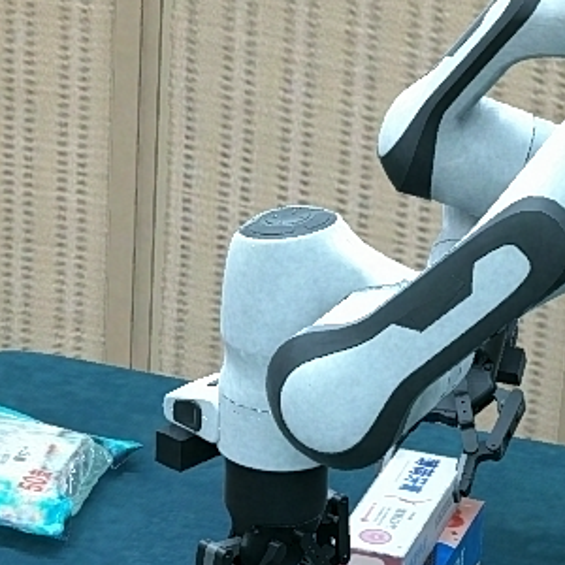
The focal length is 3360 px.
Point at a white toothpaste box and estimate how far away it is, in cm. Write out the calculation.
Pixel: (422, 492)
Endpoints: (359, 502), (433, 547)
Size in the image = √((433 - 359)² + (547 - 502)²) = 87 px
Actual size ≈ 7.1 cm
Depth = focal length × actual size / size in the image = 3360 × 7.1 / 87 = 274.2 cm
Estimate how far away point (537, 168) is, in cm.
216.1
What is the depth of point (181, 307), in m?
3.722
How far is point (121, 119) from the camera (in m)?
3.651
